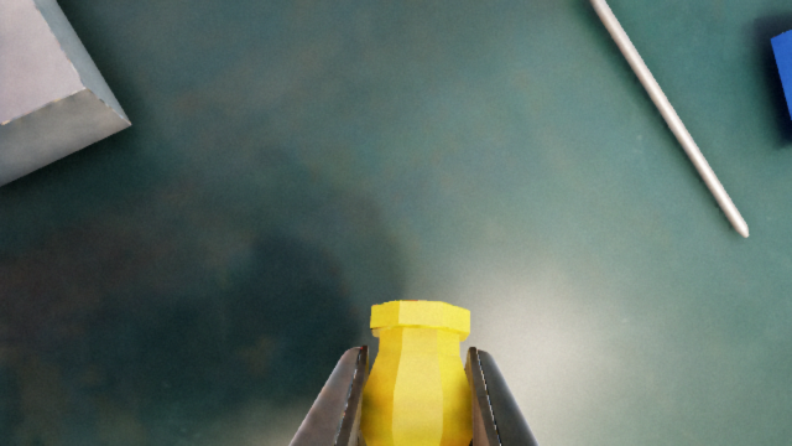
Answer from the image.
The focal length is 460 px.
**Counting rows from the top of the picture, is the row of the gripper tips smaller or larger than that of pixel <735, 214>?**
larger

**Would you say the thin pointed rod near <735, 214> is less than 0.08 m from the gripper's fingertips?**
no

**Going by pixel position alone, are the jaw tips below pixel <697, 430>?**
no

